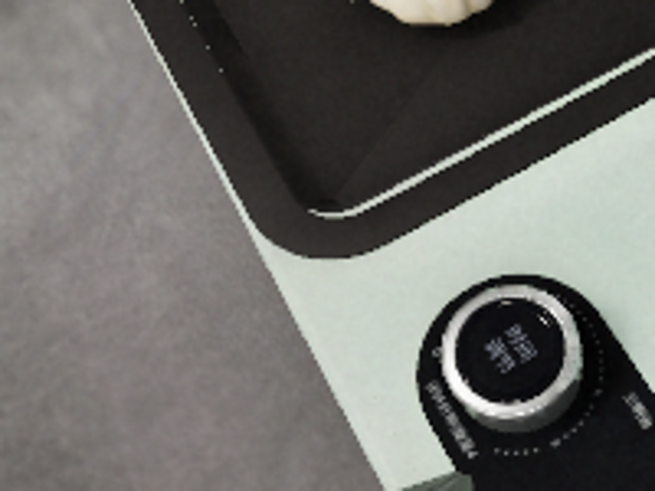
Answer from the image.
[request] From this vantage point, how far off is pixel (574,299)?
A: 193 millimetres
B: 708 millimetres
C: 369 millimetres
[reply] A
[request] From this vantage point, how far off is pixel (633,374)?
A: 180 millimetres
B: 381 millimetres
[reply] A
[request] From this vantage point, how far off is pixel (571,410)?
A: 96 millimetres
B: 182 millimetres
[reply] B
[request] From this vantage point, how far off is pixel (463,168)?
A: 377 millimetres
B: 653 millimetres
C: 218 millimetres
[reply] C
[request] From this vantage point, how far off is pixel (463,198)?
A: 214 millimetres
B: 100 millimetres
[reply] A
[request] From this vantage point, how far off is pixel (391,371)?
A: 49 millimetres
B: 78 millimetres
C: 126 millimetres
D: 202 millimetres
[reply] D
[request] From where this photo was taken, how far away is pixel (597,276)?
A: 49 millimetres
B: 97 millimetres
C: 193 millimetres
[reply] C
